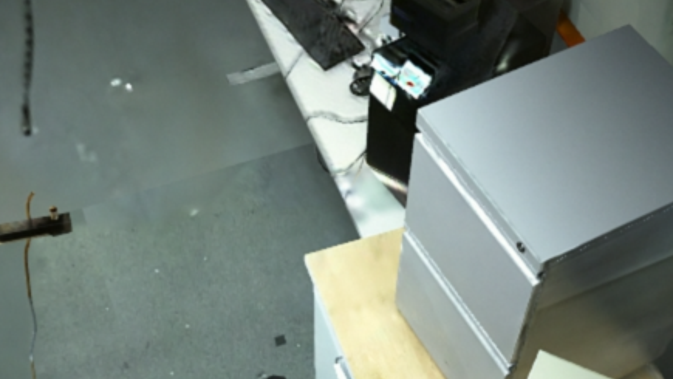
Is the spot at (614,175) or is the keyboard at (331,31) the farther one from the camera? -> keyboard at (331,31)
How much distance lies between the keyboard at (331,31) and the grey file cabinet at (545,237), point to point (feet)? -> 6
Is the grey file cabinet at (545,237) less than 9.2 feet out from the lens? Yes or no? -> Yes
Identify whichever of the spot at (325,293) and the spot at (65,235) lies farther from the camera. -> spot at (65,235)
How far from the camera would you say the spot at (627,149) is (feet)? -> 6
